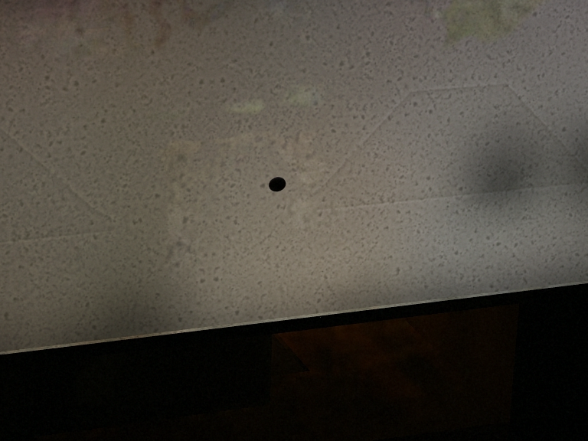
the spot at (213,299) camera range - 10 feet.
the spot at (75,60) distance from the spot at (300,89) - 1 foot.
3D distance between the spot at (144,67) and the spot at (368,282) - 2 feet.
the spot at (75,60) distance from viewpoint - 9 feet.
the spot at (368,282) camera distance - 10 feet.
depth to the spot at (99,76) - 9 feet.
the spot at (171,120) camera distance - 9 feet.
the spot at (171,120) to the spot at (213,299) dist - 1 foot.
